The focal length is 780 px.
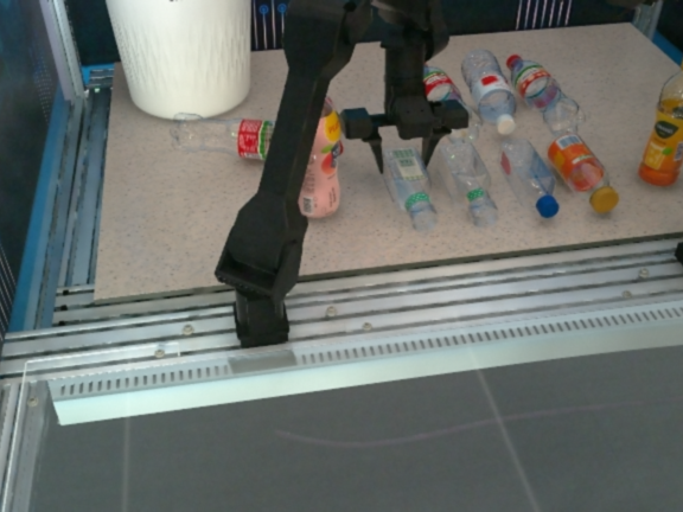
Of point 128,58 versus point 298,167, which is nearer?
point 298,167

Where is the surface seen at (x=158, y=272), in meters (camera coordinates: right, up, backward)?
(-0.251, -0.022, -1.069)

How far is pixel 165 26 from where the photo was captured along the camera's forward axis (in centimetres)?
125.0

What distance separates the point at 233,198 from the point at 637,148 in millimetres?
678

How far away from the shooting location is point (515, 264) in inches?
43.52

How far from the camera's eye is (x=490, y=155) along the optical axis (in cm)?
129.8

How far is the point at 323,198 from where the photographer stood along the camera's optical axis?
3.729ft

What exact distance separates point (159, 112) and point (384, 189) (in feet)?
1.45

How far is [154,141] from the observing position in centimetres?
132.6

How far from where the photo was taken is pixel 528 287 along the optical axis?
3.453ft

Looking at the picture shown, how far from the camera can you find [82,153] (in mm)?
1314

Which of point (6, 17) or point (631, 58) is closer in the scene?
point (6, 17)

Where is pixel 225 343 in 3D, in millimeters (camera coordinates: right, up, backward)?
(-143, -108, -969)

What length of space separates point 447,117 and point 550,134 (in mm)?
282

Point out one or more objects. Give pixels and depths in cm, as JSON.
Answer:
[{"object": "clear plastic bottle", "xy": [527, 164], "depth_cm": 118.7}]

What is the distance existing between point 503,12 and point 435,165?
1.811 feet

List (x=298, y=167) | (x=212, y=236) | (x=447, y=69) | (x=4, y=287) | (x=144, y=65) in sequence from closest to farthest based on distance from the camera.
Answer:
(x=298, y=167), (x=4, y=287), (x=212, y=236), (x=144, y=65), (x=447, y=69)

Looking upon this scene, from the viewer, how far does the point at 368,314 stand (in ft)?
3.35
